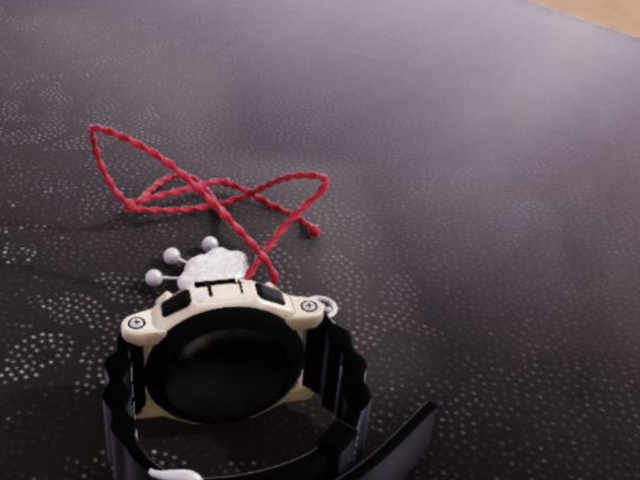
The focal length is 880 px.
<question>Find the depth of the red cord necklace seen at <229, 268>. Roughly is fine. Reply in plain English.</question>
<answer>Roughly 12 inches.</answer>
<question>What's the camera depth reading for the surface at <268, 332>? Roughly is fine. Reply in plain English.</question>
<answer>It's about 9 inches away.</answer>
<question>What's the straight distance from the red cord necklace seen at <229, 268> over to the surface at <307, 311>? Roughly is fine. Reply in plain English.</question>
<answer>Roughly 3 inches.</answer>
<question>What's the range from the camera to the surface at <344, 459>? Roughly is fine. Reply in plain English.</question>
<answer>I'd estimate 9 inches.</answer>
<question>the depth at the surface at <283, 389>? Roughly is fine. Reply in plain English.</question>
<answer>About 10 inches from the camera.</answer>
<question>How far back from the lens is the surface at <348, 361>? Roughly is fine. Reply in plain English.</question>
<answer>Its depth is about 9 inches.</answer>
